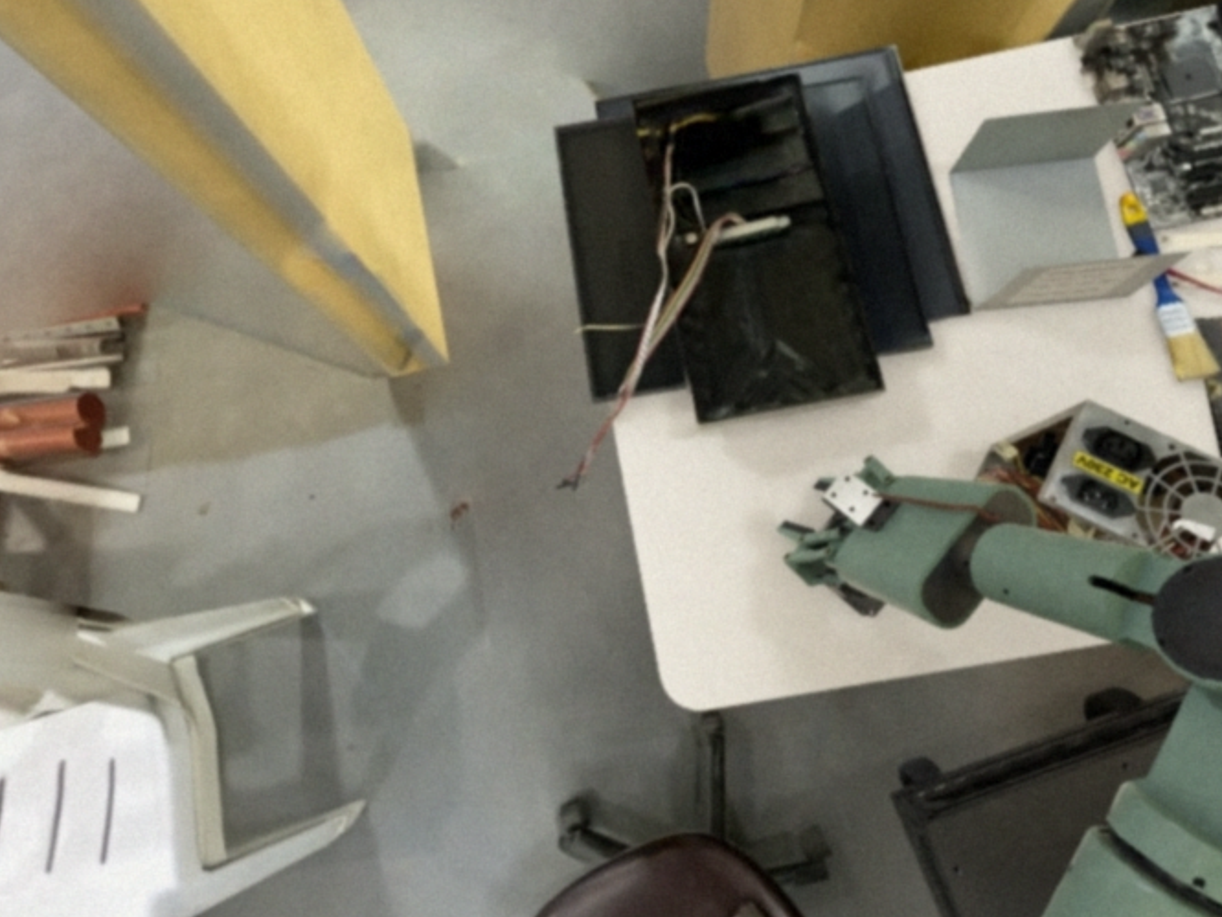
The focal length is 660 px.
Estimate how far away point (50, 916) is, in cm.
83.3
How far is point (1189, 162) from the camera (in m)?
0.647
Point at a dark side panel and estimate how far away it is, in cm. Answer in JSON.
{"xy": [903, 146], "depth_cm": 68.3}
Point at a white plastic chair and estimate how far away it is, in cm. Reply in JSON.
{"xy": [72, 851], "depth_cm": 86.4}
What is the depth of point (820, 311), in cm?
62.1
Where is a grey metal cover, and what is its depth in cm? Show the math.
Position in the image: (1007, 232)
Edges: (1058, 110), (1080, 300)
Span in the image = √((1080 − 1058)² + (300 − 110)²) = 191 px
Physical span ≈ 17.4 cm
Depth = focal length × physical span ÷ span in the image = 660 × 17.4 ÷ 191 = 60.1 cm
